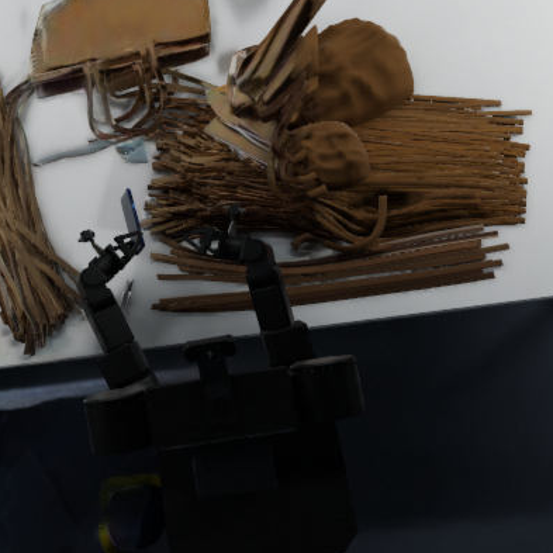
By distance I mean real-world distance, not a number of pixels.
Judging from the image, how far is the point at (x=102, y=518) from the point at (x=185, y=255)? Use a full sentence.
The segment joining the point at (x=102, y=518) and the point at (x=185, y=255) has a length of 1.12 meters.
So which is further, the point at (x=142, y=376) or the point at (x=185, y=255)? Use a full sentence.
Of the point at (x=142, y=376) and the point at (x=185, y=255), the more distant from the viewpoint is the point at (x=185, y=255).
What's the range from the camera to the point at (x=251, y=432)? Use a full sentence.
The distance from the camera to the point at (x=251, y=432) is 1.14 meters.
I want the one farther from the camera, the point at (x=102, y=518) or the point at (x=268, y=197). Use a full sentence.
Measured from the camera, the farther of the point at (x=102, y=518) and the point at (x=268, y=197) is the point at (x=102, y=518).
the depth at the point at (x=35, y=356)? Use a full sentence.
By my estimate, the point at (x=35, y=356) is 1.71 meters from the camera.
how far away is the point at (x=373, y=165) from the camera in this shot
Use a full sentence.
From the lens, the point at (x=373, y=165) is about 1.78 meters away.
